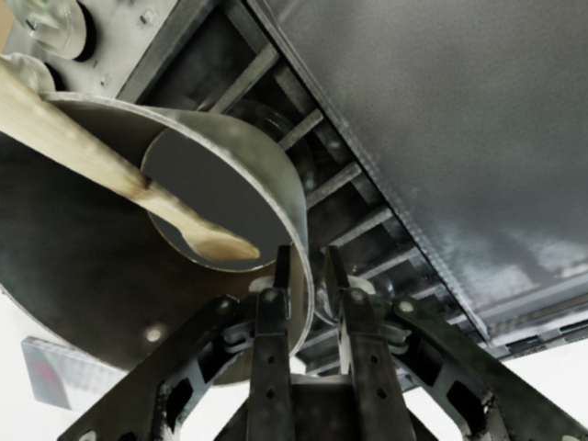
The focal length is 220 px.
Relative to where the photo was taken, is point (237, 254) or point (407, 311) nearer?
point (407, 311)

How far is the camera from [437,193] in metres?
0.218

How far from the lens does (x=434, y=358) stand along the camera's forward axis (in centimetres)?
8.7

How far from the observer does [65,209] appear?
0.521 feet

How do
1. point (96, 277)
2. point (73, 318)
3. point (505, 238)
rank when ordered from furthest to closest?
point (505, 238), point (96, 277), point (73, 318)

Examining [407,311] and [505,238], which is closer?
[407,311]

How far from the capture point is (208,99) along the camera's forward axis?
0.799 feet

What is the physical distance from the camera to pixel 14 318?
16.85 inches

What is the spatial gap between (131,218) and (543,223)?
1.316ft

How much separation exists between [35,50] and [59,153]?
0.856 feet

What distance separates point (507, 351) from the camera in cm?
30.4

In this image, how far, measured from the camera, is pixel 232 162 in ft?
0.271

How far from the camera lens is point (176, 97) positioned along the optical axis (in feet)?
0.756

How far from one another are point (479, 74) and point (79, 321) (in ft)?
1.161

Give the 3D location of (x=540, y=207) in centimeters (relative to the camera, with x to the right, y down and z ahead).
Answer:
(23.4, -1.2, 21.4)

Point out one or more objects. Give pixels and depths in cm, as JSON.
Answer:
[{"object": "stove grate", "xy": [163, 50], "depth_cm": 18.2}]

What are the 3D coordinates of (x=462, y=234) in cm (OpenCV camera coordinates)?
(17.5, 1.5, 23.4)

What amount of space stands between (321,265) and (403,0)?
0.923 ft
